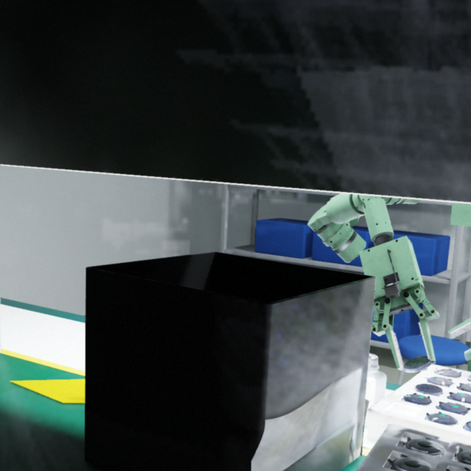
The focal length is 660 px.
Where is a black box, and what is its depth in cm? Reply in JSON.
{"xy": [258, 413], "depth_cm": 78.2}
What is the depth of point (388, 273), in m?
1.18
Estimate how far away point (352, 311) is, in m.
0.94
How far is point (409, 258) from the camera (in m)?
1.17
